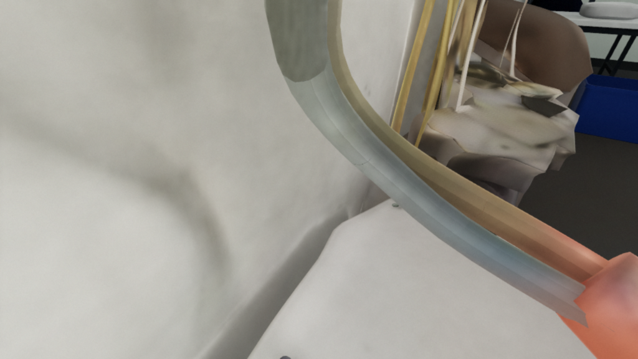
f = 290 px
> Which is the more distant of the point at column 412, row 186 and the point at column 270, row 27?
The point at column 412, row 186
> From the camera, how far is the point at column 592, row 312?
71 mm
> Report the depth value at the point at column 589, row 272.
81 mm
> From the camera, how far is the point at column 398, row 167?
88 mm
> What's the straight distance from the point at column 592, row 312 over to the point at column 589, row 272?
15 mm
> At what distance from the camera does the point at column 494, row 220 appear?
92 mm
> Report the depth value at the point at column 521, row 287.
80 mm
